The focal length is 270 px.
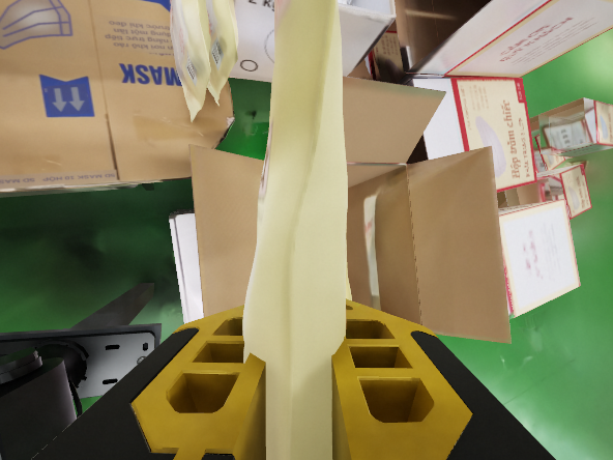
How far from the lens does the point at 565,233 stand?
1.715ft

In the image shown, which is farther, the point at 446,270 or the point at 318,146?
the point at 446,270

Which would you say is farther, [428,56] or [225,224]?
[428,56]

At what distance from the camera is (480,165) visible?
291 millimetres

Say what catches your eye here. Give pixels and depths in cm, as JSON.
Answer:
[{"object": "yellow plastic bag", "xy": [191, 32], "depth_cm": 26.9}]

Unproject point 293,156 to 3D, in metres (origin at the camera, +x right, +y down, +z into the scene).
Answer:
(-0.002, -0.013, 0.048)

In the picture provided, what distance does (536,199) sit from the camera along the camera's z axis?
1.402m

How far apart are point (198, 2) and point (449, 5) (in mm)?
441

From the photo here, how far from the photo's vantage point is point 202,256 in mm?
202

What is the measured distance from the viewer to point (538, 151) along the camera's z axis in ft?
4.748

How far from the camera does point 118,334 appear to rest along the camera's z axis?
329 mm

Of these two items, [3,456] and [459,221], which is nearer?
[3,456]

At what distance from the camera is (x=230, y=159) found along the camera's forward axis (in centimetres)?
23.1

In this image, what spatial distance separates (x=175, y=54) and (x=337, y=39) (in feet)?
1.325

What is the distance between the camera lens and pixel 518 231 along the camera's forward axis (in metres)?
0.470

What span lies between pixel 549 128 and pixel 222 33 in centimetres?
184.2

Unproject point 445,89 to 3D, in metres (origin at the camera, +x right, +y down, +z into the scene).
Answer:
(0.233, -0.235, 0.468)

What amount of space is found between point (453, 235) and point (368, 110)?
0.165 m
